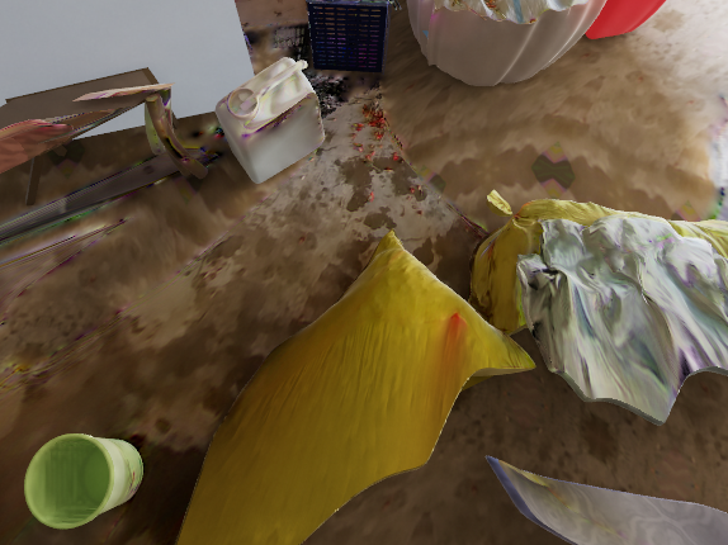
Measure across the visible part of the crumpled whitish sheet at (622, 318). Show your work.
Real size ≈ 63.8 cm
Opposite edges: (622, 214), (622, 406)
Apparent size = 406 - 214 = 192 px
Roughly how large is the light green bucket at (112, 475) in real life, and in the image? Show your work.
Real size ≈ 39.0 cm
Opposite edges: (27, 504), (133, 446)
Apparent size = √((133 - 27)² + (504 - 446)²) = 121 px
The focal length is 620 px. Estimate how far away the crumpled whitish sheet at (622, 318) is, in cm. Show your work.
Distance from the camera = focal length × real size / apparent size = 620 × 63.8 / 192 = 206.0 cm
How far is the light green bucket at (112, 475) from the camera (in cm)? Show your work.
Distance from the camera = focal length × real size / apparent size = 620 × 39.0 / 121 = 199.8 cm
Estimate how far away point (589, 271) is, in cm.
201.5
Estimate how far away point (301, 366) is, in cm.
203.2
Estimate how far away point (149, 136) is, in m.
2.429
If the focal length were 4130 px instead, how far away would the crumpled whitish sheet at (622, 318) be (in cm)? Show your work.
Distance from the camera = focal length × real size / apparent size = 4130 × 63.8 / 192 = 1372.4 cm
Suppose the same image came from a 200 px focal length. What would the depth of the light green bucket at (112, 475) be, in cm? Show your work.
Distance from the camera = focal length × real size / apparent size = 200 × 39.0 / 121 = 64.5 cm
